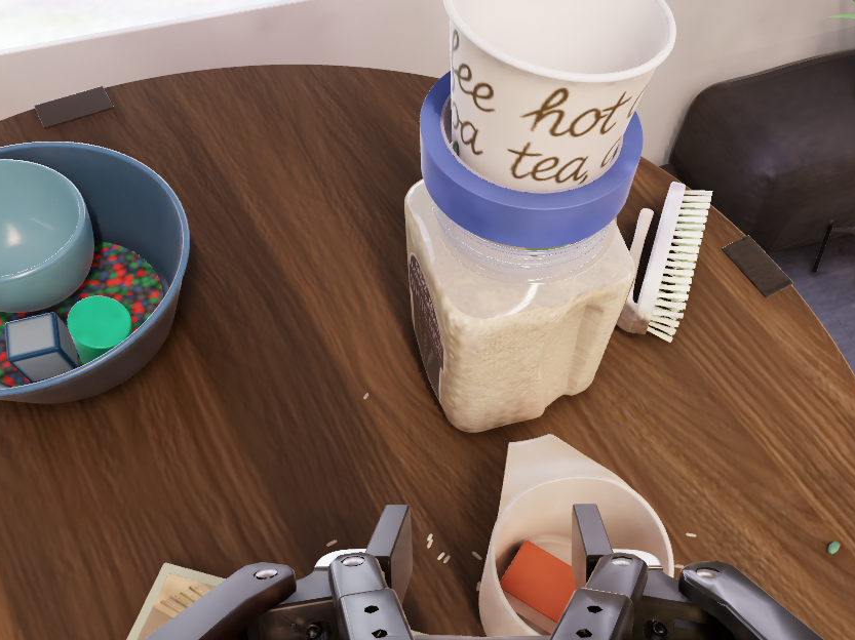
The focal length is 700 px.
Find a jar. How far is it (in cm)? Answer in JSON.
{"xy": [468, 293], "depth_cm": 32.6}
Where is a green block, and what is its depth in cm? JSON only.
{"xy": [85, 317], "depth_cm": 36.1}
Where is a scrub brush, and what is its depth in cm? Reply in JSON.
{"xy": [657, 264], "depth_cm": 46.1}
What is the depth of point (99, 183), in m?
0.438
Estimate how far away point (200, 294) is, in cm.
46.1
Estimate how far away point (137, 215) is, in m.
0.445
